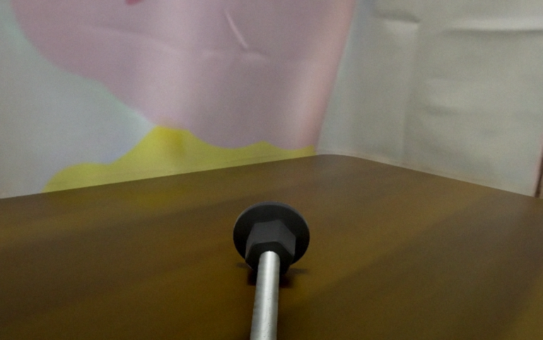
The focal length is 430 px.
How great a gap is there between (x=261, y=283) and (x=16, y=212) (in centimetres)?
18.2

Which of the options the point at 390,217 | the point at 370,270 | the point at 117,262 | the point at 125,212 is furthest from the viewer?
the point at 390,217

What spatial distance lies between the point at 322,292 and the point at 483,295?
0.087m

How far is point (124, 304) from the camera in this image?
0.181 meters

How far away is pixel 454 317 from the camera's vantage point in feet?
0.647

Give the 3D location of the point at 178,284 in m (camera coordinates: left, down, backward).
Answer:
(0.044, 0.054, -0.202)

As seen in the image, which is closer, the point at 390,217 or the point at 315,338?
the point at 315,338

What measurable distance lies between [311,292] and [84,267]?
111 millimetres

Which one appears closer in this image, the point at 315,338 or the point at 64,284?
the point at 315,338

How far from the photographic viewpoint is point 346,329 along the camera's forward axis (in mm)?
179

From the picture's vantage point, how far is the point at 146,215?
287 mm

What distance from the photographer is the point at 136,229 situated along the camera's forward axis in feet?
0.858

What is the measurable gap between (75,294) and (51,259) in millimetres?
39

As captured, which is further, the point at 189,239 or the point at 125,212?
the point at 125,212

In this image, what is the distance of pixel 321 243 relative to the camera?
27.0 cm

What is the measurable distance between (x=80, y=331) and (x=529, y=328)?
19.3 cm

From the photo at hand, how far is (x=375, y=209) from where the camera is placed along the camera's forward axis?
14.01 inches

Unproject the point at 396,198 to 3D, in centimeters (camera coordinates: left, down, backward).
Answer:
(-11.7, 2.7, -39.7)

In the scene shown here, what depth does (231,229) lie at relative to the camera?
27.7 centimetres

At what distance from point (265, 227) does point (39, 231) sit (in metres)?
0.135

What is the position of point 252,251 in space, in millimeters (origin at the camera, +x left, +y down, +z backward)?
(9, 38, -200)

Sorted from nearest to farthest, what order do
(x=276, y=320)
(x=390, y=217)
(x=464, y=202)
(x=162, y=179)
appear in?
(x=276, y=320)
(x=390, y=217)
(x=162, y=179)
(x=464, y=202)

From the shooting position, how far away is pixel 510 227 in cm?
34.5
